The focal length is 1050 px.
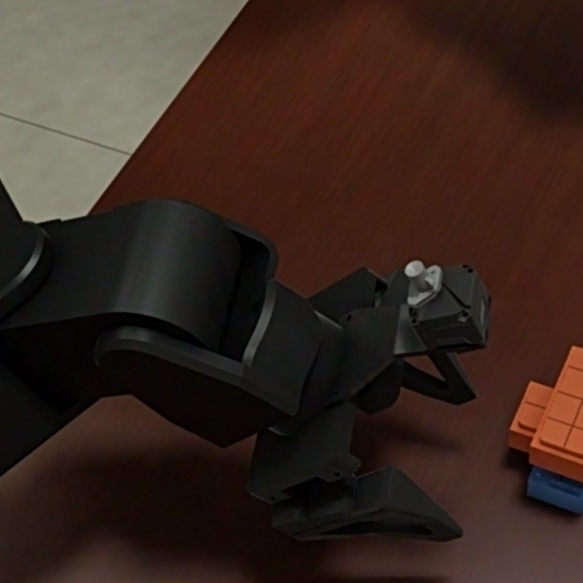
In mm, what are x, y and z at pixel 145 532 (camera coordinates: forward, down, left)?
(581, 135, 81)

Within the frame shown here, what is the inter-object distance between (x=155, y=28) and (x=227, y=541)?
5.167ft

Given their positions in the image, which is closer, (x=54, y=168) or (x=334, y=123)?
(x=334, y=123)

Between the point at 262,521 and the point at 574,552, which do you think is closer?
the point at 574,552

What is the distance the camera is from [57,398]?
48.3cm

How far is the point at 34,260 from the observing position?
432 mm

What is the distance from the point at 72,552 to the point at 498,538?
0.235 metres

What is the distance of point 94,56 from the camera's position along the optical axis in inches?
77.90

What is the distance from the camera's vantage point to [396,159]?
0.716m

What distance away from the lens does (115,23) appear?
2024 mm

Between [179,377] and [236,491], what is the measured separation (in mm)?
184

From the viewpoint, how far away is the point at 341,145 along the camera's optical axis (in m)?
0.731

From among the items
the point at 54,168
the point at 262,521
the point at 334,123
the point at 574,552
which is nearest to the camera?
the point at 574,552

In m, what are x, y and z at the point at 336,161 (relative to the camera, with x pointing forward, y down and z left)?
(0.723, -0.088, -0.031)

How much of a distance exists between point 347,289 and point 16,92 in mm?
1595

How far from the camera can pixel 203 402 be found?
1.426ft

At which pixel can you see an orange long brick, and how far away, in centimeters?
(556, 440), 50.8 centimeters

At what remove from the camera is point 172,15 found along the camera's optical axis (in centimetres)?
201.2
